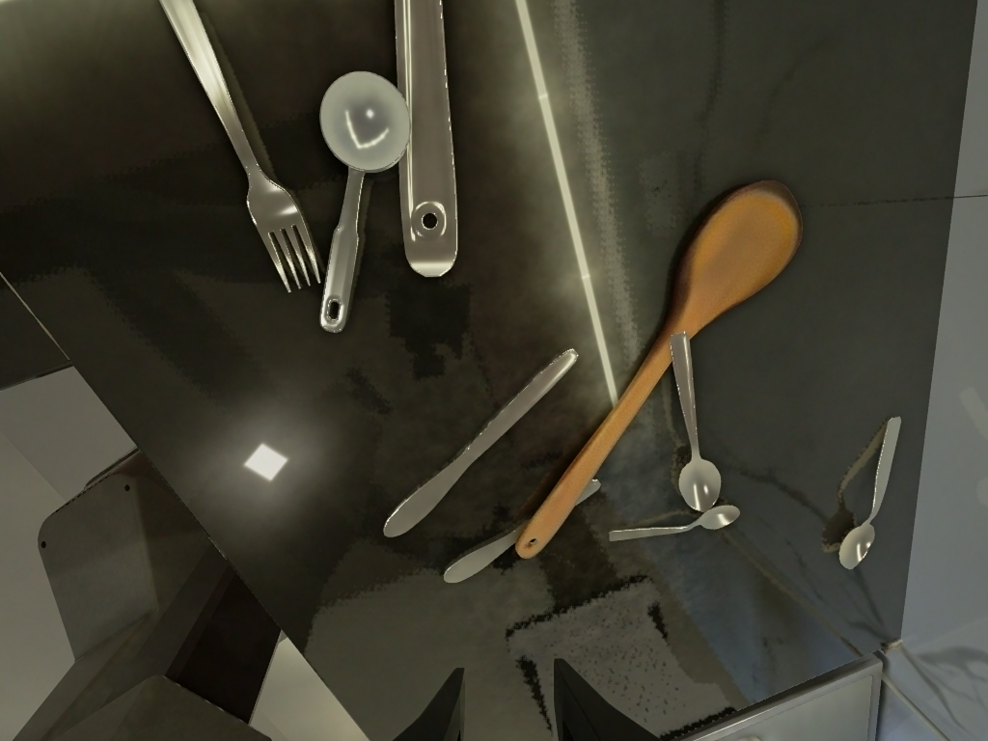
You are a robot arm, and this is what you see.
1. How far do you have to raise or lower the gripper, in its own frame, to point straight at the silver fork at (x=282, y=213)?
up 177 millimeters
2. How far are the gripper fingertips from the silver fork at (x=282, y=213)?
about 230 millimeters
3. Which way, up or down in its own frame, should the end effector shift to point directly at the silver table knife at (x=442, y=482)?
up
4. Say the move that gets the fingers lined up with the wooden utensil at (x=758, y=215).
right 161 millimeters; up 192 millimeters
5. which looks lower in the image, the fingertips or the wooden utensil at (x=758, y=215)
the fingertips
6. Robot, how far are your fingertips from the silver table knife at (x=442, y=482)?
about 165 millimeters
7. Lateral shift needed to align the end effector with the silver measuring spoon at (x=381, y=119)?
left 61 millimeters
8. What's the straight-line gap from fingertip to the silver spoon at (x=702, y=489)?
about 260 millimeters
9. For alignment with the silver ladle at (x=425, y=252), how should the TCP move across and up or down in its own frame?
left 44 millimeters; up 163 millimeters
